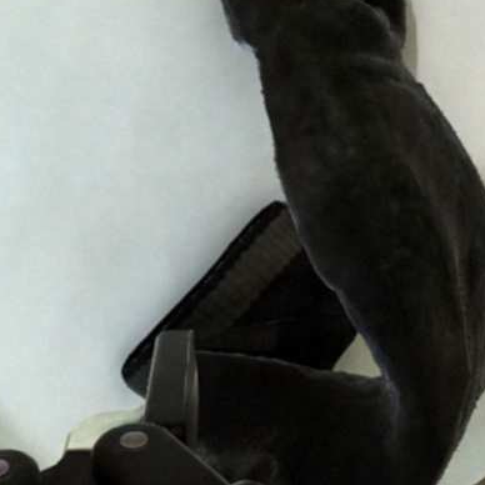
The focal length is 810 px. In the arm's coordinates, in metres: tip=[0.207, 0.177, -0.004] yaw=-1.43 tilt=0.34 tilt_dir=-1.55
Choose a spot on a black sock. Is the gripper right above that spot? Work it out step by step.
Black sock: pixel (359, 113)
Spot straight below the gripper: (362, 333)
Gap right in the image ~ 0.004 m
Gap up in the image ~ 0.046 m
Image right, in the arm's axes = (cos(yaw), sin(yaw)) = (cos(-1.43), sin(-1.43)) = (0.140, -0.990)
Image up, in the arm's axes = (-sin(yaw), cos(yaw)) = (0.990, 0.140)
Move = gap right * image right + gap up * image up = 0.004 * (0.140, -0.990) + 0.046 * (0.990, 0.140) = (0.046, 0.002) m
Goal = tip + move = (0.207, 0.177) + (0.046, 0.002) = (0.253, 0.179) m
Distance to move = sqrt(0.046**2 + 0.002**2) = 0.046 m
Lined up (within 0.02 m)? 0.046 >= 0.02, so no
